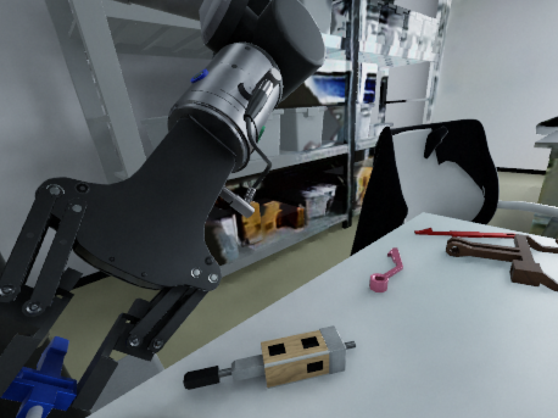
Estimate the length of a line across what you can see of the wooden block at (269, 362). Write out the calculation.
True size ≈ 15.3 cm
Edges: (183, 381), (355, 345)
Size in the image = √((355 − 183)² + (381 − 345)²) = 176 px
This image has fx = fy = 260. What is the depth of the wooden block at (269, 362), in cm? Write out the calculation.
Distance from the camera = focal length × true size ÷ size in the image = 260 × 15.3 ÷ 176 = 22.6 cm
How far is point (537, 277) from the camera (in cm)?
31.8
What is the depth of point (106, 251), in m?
0.12
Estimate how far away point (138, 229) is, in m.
0.13
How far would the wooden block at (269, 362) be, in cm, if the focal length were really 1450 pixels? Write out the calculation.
Distance from the camera = focal length × true size ÷ size in the image = 1450 × 15.3 ÷ 176 = 126.1 cm
